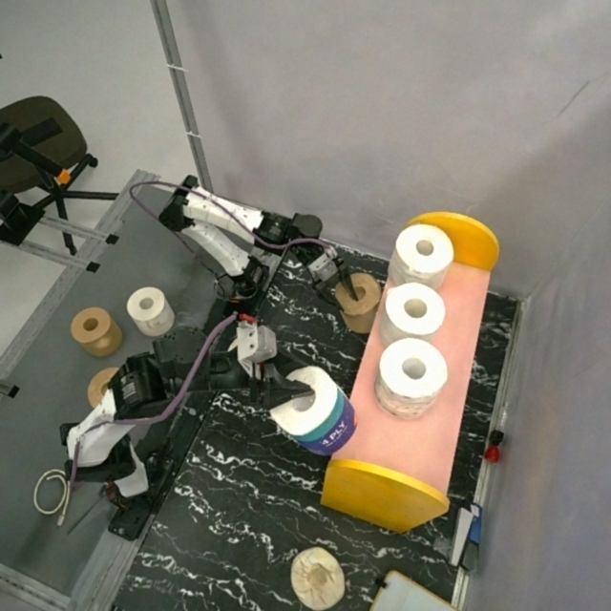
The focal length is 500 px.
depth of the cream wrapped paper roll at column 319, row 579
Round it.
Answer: 104 cm
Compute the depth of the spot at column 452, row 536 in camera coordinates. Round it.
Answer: 118 cm
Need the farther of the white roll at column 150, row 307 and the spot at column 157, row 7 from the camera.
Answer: the white roll at column 150, row 307
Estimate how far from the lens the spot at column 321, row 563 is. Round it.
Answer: 104 cm
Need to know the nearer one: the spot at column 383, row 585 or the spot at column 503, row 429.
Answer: the spot at column 383, row 585
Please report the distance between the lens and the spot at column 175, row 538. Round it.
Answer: 118 cm
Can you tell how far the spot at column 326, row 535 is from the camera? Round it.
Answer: 118 cm
